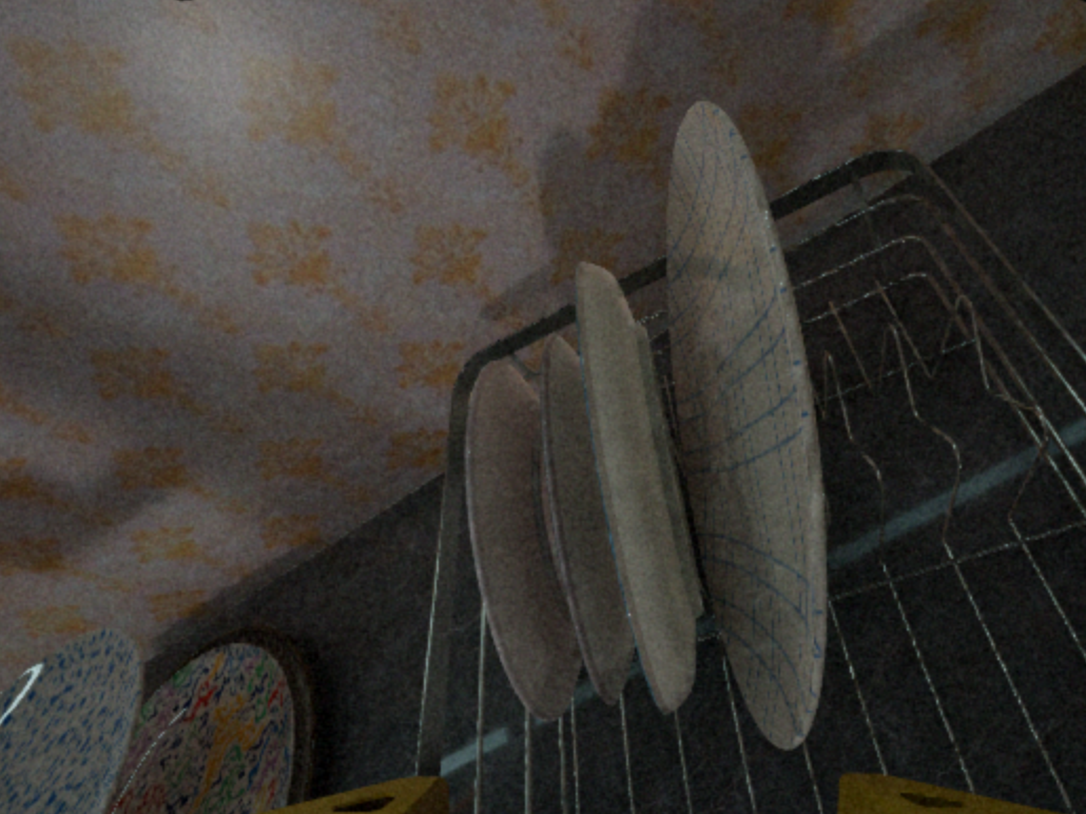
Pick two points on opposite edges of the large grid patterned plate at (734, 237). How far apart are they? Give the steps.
Real span ≈ 22.4 cm
Edge pixels: (707, 101), (788, 750)
Apparent span = √((788 - 707)² + (750 - 101)²) = 654 px
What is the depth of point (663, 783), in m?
0.33
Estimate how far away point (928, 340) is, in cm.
39.2
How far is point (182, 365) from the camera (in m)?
0.43
